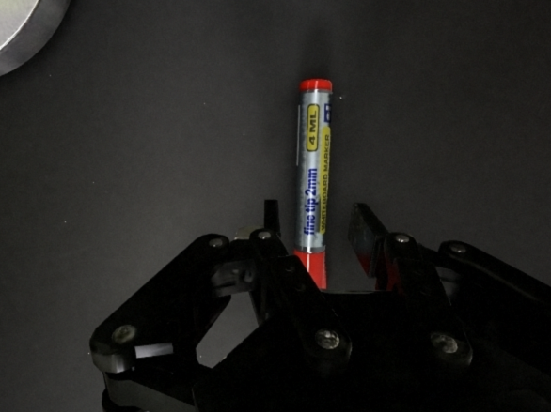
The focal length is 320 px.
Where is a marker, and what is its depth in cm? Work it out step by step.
Position in the image: (308, 237)
Endpoints: (309, 253), (315, 78)
Size in the image = sqrt((315 - 309)**2 + (253 - 78)**2) = 175 px
True size ~ 9.3 cm
Distance from the camera = focal length * true size / size in the image = 320 * 9.3 / 175 = 17.0 cm
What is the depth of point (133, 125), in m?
0.188
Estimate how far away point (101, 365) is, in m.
0.074
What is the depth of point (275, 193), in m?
0.192
